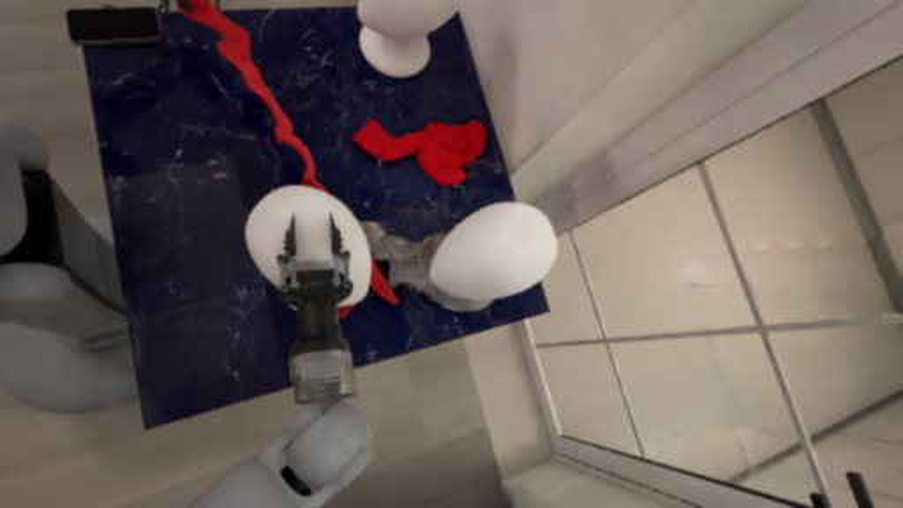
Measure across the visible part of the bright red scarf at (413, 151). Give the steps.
Physical span: about 25.3 cm
Endpoints: (368, 151), (479, 153)
Span in pixels = sqrt((479 - 368)^2 + (153 - 151)^2) = 111 px
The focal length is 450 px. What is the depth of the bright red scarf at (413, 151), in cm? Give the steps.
Depth = focal length * physical span / span in pixels = 450 * 25.3 / 111 = 102.6 cm
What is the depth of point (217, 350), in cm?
82.5
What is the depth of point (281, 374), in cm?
84.5
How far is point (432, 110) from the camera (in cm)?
106.0
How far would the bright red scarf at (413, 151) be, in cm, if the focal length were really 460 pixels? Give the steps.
Depth = focal length * physical span / span in pixels = 460 * 25.3 / 111 = 104.8 cm
